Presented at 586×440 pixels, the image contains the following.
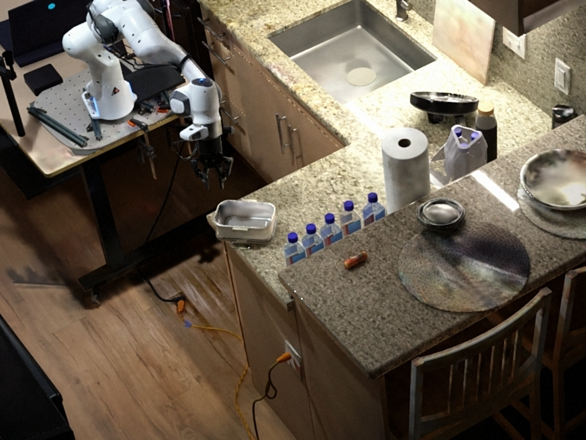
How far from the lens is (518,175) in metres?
4.39

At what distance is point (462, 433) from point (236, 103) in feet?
5.45

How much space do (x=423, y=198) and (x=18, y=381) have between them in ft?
4.48

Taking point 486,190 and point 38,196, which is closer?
point 486,190

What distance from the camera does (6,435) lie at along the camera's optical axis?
410.5 cm

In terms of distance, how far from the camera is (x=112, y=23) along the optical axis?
14.942ft

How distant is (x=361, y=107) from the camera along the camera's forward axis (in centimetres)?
489.6

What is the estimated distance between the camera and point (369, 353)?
392.8cm

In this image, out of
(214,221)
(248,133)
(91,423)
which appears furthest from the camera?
(248,133)

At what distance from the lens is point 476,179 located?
4.40 metres

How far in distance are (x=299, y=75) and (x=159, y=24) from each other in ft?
3.40

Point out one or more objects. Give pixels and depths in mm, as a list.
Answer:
- round woven placemat (467, 253): 4164 mm
- cabinet door (304, 136): 5166 mm
- lunch box (247, 222): 4512 mm
- dish (566, 170): 4371 mm
- white paper towel roll (411, 146): 4290 mm

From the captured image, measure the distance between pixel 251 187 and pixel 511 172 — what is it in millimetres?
1756

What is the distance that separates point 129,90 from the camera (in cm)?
513.2

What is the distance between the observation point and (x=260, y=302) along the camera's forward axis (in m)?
4.58

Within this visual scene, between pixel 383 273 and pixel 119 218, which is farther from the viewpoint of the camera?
pixel 119 218

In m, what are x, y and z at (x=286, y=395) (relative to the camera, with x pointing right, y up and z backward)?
(-0.023, -0.600, -4.810)

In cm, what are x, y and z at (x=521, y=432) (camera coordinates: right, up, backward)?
(79.5, -73.9, -487.3)
